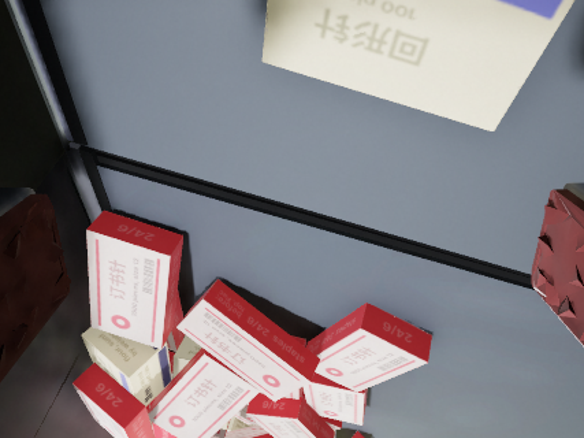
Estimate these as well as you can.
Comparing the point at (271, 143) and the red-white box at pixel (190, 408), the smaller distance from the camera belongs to the point at (271, 143).
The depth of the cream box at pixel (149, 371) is two hundred sixty-three millimetres.
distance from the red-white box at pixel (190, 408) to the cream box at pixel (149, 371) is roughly forty millimetres
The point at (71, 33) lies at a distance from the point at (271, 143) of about sixty-eight millimetres.
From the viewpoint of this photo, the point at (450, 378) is two hundred seventy-three millimetres away.
